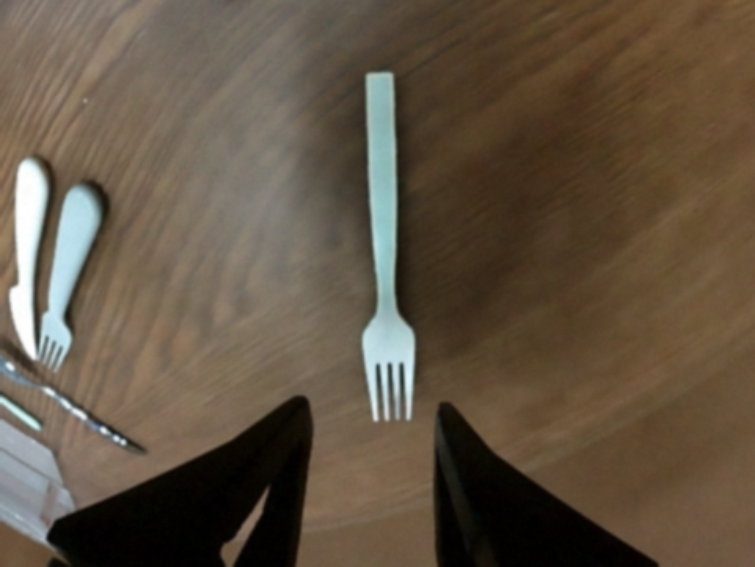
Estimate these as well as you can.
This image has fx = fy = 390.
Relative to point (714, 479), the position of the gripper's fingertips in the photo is higher.
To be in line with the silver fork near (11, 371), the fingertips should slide 11.4 inches to the left.
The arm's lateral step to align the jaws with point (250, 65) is 1.7 inches to the left.
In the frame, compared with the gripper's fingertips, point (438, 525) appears lower.
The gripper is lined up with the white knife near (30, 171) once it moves 6.3 inches to the left and 3.1 inches up.
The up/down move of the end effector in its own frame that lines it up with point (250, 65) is 4.1 inches up.
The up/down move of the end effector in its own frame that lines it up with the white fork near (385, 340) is 0.9 inches down.
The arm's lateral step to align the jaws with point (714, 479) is 9.8 inches to the right.
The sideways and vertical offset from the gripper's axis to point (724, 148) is 6.6 inches to the right and 3.3 inches up.
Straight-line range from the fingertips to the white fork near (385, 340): 3.3 inches.
